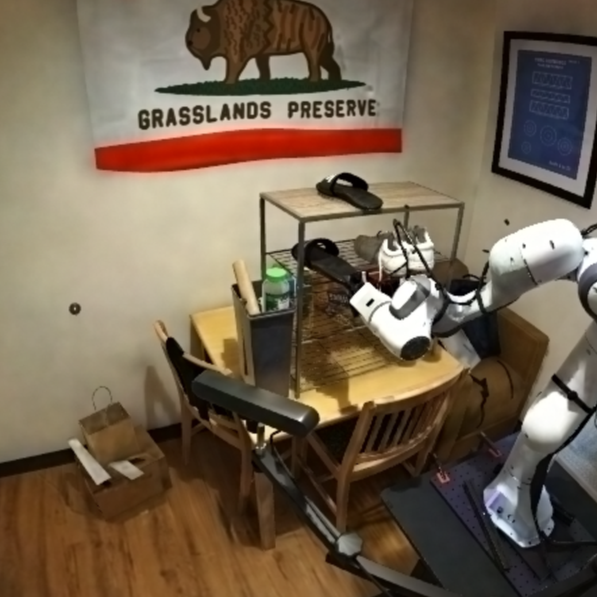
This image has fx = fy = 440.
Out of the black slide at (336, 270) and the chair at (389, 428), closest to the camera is the black slide.
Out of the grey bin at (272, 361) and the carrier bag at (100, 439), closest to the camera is the grey bin.
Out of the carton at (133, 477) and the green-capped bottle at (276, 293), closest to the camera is the green-capped bottle.
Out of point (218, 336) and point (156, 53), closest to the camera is point (156, 53).
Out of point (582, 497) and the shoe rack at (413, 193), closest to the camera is point (582, 497).
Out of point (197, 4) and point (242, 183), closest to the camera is point (197, 4).
